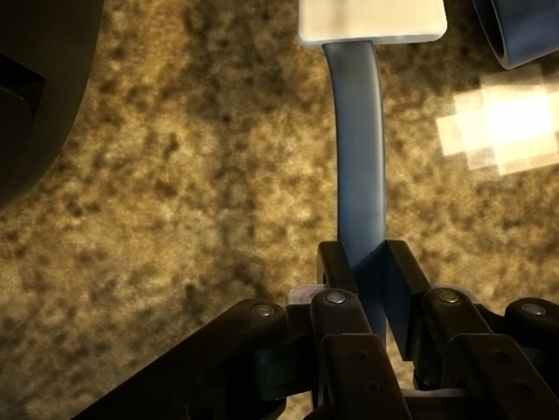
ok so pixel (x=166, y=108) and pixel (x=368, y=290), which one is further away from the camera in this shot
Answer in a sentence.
Pixel (x=166, y=108) is the farther one.

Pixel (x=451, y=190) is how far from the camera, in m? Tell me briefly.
Depth: 0.24 m.

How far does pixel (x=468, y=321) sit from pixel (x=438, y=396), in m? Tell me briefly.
~0.03 m

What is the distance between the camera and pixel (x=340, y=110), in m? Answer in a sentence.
It's about 0.17 m away.

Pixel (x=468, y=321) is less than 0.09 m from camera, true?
No.

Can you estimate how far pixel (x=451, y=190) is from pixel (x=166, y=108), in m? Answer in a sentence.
I get 0.14 m.

